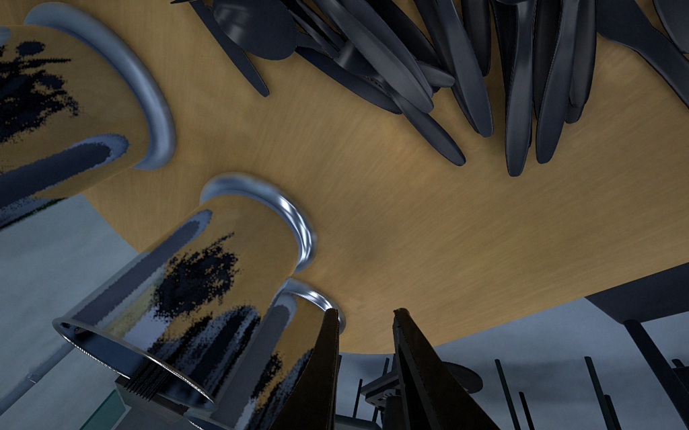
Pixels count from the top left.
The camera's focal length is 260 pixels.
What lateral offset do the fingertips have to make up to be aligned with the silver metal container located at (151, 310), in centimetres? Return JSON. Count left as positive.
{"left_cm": 13.4}
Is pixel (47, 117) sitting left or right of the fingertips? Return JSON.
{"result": "left"}
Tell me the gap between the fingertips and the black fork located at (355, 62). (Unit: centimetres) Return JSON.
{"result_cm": 14.0}
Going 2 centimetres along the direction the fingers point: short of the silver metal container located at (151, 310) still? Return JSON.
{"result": true}
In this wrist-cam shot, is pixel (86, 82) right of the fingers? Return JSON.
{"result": false}
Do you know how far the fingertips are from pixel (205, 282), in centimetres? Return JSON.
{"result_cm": 13.6}
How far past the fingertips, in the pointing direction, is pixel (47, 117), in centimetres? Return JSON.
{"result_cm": 11.5}
